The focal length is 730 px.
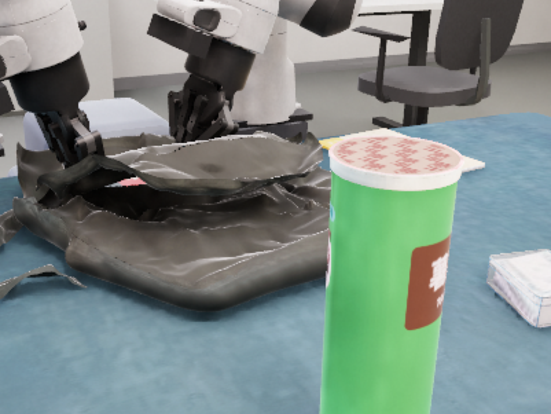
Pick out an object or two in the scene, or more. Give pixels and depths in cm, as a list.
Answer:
- dark backpack (230, 253): 68.2 cm
- green chip can (393, 377): 39.7 cm

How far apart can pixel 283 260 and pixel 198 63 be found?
0.979 ft

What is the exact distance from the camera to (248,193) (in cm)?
82.5

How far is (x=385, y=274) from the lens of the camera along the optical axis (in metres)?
0.375

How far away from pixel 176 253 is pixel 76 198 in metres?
0.134

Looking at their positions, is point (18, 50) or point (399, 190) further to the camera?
point (18, 50)

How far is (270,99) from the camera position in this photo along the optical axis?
1.193 meters

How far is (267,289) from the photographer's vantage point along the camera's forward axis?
640 mm

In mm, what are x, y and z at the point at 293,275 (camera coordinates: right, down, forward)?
(16, 61, 651)

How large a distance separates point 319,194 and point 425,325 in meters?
0.445

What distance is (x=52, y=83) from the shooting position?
0.717 metres

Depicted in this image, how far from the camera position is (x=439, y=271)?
0.385 metres

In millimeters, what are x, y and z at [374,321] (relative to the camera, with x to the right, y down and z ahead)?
(52, 60, 386)

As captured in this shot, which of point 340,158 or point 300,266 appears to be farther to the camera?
point 300,266

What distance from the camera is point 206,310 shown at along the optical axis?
615 mm

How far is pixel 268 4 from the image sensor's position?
32.40 inches

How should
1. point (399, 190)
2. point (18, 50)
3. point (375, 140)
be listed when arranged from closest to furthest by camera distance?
point (399, 190)
point (375, 140)
point (18, 50)

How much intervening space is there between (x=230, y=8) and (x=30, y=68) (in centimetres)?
22.7
